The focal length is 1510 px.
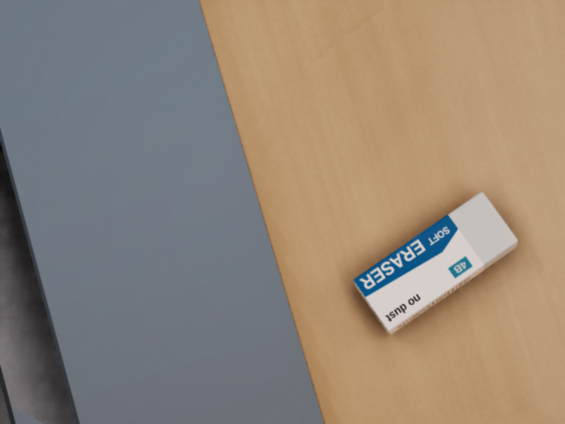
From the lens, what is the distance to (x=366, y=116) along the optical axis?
0.419 m

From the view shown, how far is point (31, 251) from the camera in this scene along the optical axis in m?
0.987

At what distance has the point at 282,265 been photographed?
1.359ft

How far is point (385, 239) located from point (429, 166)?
0.024 meters

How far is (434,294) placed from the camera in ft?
1.301

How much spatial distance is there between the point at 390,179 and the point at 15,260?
1.986 feet

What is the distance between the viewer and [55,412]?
3.162 ft

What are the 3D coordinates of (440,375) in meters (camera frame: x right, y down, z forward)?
(0.042, 0.044, 0.405)

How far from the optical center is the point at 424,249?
0.399 m

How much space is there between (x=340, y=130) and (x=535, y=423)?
0.096m

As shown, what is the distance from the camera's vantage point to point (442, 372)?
0.405 metres

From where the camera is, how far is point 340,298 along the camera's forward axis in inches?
16.18

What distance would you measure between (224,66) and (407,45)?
0.170ft

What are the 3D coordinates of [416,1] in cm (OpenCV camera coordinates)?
(3.8, -5.9, 42.3)

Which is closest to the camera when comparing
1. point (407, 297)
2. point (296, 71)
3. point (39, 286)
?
point (407, 297)

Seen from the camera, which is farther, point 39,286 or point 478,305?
point 39,286

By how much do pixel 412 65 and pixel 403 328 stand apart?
73mm

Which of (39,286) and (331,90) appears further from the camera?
(39,286)

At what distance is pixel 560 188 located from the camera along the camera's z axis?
41.0 cm

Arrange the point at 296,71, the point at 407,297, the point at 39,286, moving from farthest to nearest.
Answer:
the point at 39,286 > the point at 296,71 > the point at 407,297

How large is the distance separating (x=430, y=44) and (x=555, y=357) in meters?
0.093

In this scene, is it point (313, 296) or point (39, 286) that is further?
point (39, 286)

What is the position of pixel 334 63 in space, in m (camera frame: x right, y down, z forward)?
(0.015, -0.042, 0.422)
